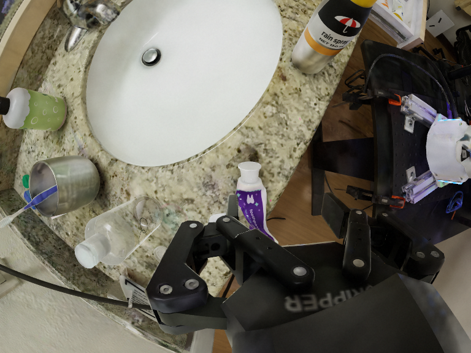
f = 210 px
The lateral shift required before the jaws line up with the green soap bottle near 48,112 is 14 inches left.
The axial distance from the jaws to the green soap bottle near 48,112 is 4 inches.
To line up with the clear bottle near 124,220, the gripper must shift left.
The grey toothbrush cup near 65,171 lies to the gripper's left.
